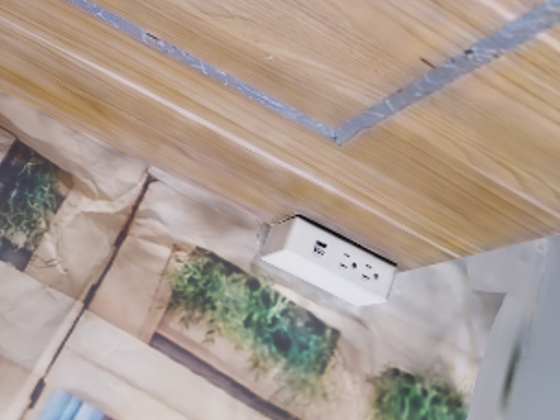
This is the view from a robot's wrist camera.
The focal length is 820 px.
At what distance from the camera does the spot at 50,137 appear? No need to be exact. It's 36 inches away.
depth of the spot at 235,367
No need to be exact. The camera is 36 inches from the spot at 235,367.
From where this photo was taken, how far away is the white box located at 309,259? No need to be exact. 36 inches from the camera.
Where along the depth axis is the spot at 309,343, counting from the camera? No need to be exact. Somewhere near 39 inches.
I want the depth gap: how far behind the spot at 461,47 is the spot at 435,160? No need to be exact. It's 6 inches farther away.
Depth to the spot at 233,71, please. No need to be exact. 27 inches or so.
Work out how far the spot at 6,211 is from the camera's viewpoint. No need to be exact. 34 inches from the camera.
